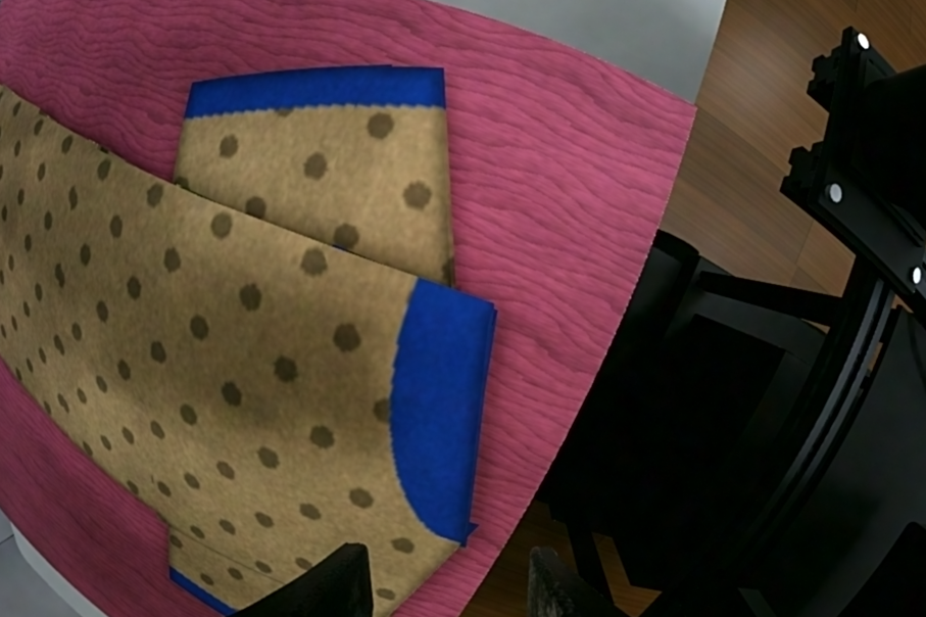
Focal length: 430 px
### Is the gripper currently to the right of the surface at (495, 466), so that it must move left?
No.

### Is the gripper currently to the right of the surface at (382, 280), so that it must move left?
Yes.

### left/right distance from the fingertips to the surface at (429, 193)
Answer in inches. Use a full sentence.
Relative to the jaws, the side-to-side position of the surface at (429, 193) is 0.3 inches to the left.

### By how much should the gripper move forward to bring its tips level with the surface at (495, 466), in inches? Use a full sentence.
In the pointing direction, the distance still to close between the jaws and the surface at (495, 466) is 2.5 inches.

### Depth to the surface at (429, 193), please. Answer in inches. Use a full sentence.
The camera sees the surface at (429, 193) at a depth of 4.9 inches.

